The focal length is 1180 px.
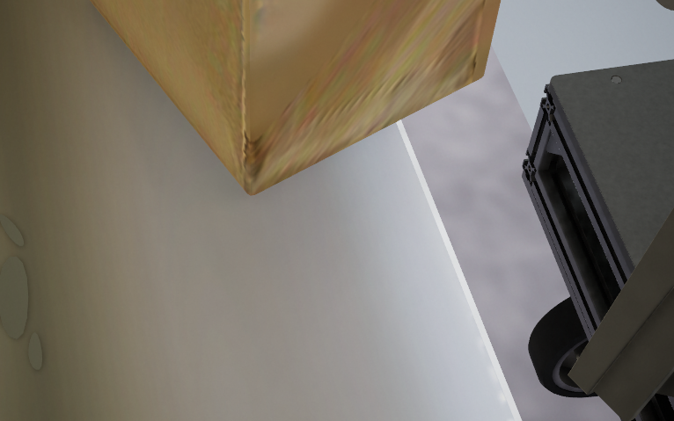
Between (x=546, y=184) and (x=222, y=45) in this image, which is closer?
(x=222, y=45)

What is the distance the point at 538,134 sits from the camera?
110.6 cm

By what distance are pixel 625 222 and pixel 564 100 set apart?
0.447 ft

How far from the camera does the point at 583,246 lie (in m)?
1.081

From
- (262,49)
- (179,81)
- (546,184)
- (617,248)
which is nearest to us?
(262,49)

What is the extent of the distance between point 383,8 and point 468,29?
0.167 feet

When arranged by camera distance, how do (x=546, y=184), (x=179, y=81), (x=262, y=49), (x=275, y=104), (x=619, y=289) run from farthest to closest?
(x=546, y=184), (x=619, y=289), (x=179, y=81), (x=275, y=104), (x=262, y=49)

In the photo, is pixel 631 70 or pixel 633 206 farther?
pixel 631 70

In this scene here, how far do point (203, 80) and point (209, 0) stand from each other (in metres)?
0.041

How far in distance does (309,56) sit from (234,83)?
2.5cm

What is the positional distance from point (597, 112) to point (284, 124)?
0.697 meters

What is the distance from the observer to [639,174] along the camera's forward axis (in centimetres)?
99.4

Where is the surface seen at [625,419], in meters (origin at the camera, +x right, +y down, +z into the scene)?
(0.047, 0.034, 0.191)

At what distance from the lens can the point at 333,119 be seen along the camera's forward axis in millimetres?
400

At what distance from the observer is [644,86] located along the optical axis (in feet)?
3.461

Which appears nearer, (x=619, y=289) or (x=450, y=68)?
(x=450, y=68)

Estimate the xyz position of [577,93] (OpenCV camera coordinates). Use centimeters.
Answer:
(21.3, -10.4, 104.5)

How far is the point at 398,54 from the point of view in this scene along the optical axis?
395 mm

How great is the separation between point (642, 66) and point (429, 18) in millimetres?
725

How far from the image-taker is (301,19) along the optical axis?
1.147ft

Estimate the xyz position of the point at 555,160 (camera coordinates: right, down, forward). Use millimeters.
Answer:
(209, -48, 1125)

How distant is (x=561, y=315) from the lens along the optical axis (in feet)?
3.976

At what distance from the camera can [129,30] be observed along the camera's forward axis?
0.430 m
